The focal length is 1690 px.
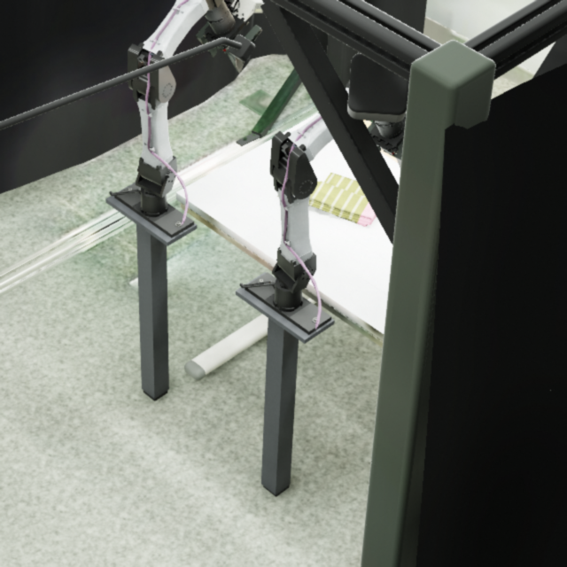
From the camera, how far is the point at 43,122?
4858 mm

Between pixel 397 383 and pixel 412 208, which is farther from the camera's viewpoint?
pixel 397 383

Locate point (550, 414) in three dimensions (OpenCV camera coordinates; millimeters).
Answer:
(399, 195, 2524)

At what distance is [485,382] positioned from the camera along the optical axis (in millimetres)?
2361

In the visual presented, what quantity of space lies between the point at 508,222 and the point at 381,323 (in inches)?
65.85

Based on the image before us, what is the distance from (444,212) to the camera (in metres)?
2.059

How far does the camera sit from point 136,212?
4.098m

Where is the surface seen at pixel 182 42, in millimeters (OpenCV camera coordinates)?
(-306, -726, 5095)

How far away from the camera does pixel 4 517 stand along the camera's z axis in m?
4.183

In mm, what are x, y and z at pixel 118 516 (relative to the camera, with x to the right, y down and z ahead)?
(-411, 578, 4200)

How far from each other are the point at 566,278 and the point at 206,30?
1.861 meters

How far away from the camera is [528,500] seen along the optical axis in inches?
103.17

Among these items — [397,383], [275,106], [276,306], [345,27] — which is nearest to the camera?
[345,27]

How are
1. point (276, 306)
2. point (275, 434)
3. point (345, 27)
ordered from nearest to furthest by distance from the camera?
1. point (345, 27)
2. point (276, 306)
3. point (275, 434)

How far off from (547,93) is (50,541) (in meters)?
2.388

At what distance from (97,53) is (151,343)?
0.955 meters

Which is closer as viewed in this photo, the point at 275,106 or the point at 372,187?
the point at 372,187

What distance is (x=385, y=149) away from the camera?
3.726m

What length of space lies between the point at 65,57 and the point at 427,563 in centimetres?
264.3

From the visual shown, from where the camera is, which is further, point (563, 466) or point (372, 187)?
point (563, 466)

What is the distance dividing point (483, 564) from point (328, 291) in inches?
53.98

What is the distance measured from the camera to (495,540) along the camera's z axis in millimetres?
2623

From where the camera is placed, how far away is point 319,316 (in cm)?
367.5
